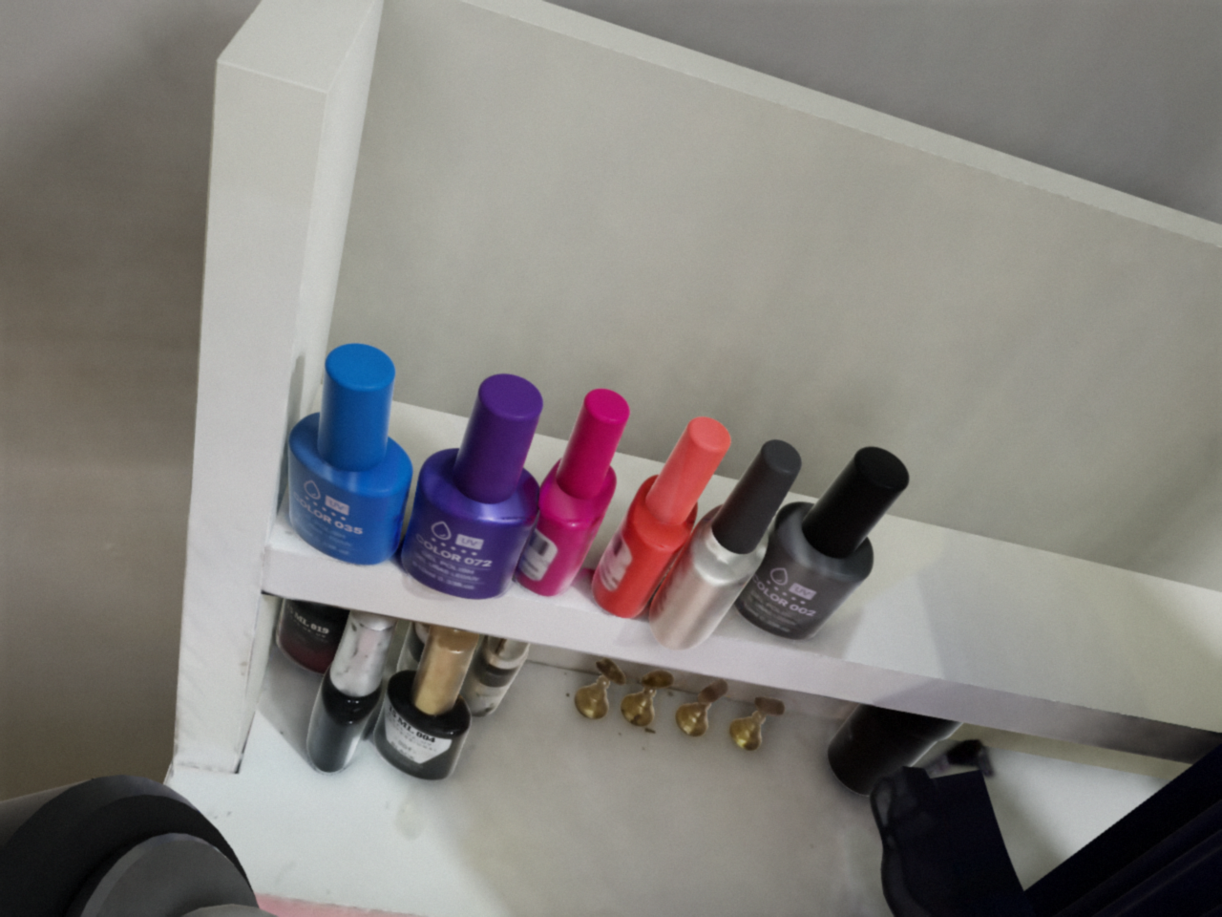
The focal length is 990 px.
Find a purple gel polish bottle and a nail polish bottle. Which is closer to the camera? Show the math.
Purple gel polish bottle: at (437, 552), depth ≈ 26.3 cm
Nail polish bottle: at (347, 718), depth ≈ 33.6 cm
Comparison: 26.3 < 33.6
Closer to the camera: purple gel polish bottle
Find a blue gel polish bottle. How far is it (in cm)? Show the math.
Location: (360, 519)
Edges: (288, 478), (406, 501)
Size in pixels = √((406 − 288)² + (501 − 478)²) = 120 px
True size ≈ 3.1 cm
Depth = focal length × true size ÷ size in pixels = 990 × 3.1 ÷ 120 = 25.6 cm
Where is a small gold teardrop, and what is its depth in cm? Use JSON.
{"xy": [687, 715], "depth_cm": 41.6}
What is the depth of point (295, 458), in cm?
24.9
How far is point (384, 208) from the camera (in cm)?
27.9
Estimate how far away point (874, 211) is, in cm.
28.0
